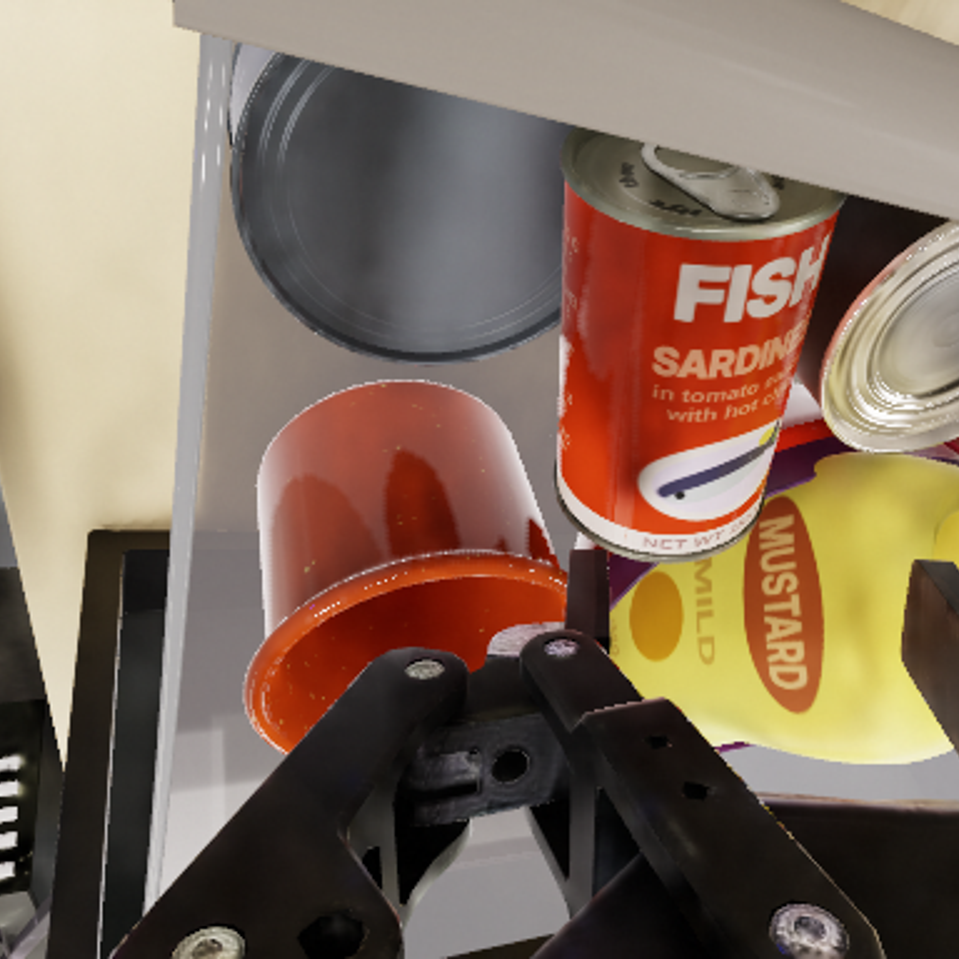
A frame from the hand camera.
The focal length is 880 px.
Prompt: Relative to the gripper's current aim, how far over and up or down is point (x=245, y=128)? Answer in centimetres. A rough figure will do.
Response: left: 9 / up: 9

Prompt: Give the depth of point (x=245, y=128) relative to the camera. Answer in centimetres. A rough figure will do. Just the number.
Response: 16

